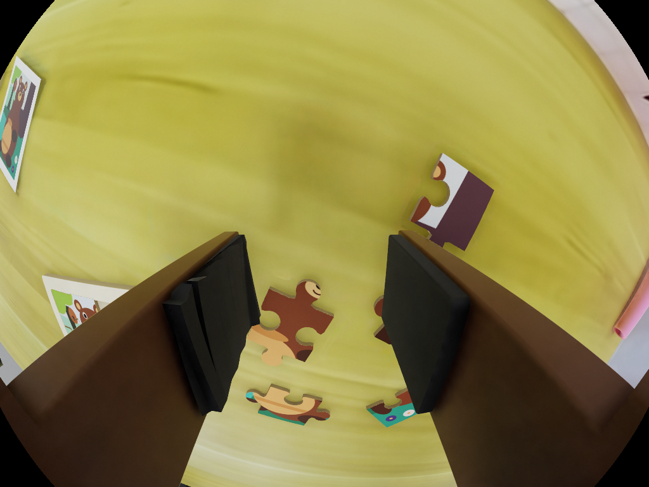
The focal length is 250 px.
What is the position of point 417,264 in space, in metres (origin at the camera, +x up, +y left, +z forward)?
(-0.004, -0.017, 0.043)

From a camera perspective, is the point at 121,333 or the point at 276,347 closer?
the point at 121,333

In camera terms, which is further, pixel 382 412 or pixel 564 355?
pixel 382 412

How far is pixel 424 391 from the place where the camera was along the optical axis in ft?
0.12

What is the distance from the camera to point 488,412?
21mm

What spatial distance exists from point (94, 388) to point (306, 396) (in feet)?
0.40

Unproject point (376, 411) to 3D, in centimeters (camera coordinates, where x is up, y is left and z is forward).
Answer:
(-9.7, -3.0, 12.0)

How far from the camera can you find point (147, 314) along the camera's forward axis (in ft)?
0.08

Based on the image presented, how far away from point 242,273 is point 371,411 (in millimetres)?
118

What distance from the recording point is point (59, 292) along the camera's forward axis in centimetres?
9.6

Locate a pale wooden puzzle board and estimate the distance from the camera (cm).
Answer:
(112,292), 9.5 cm

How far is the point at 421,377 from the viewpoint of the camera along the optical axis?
3.7 cm

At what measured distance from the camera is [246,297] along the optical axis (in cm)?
6.3

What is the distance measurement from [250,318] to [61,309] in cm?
16.8

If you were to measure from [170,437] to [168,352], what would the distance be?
1.3cm

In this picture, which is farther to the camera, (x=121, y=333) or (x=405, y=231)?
(x=405, y=231)

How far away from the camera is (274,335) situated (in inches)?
4.06

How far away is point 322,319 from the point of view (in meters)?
0.10
